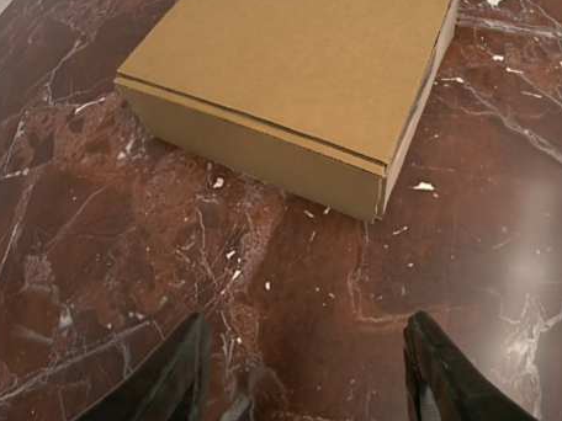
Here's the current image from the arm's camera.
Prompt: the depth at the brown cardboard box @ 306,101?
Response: 16.2 centimetres

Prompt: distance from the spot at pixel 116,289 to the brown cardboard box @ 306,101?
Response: 14.3 centimetres

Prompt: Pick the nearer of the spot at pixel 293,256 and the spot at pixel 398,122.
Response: the spot at pixel 398,122

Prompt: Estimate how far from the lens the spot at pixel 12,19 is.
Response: 33.9 centimetres

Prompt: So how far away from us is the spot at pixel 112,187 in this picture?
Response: 22.3 centimetres

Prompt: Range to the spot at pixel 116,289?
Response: 19.8 centimetres

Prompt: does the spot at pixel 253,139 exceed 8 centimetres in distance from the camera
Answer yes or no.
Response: yes

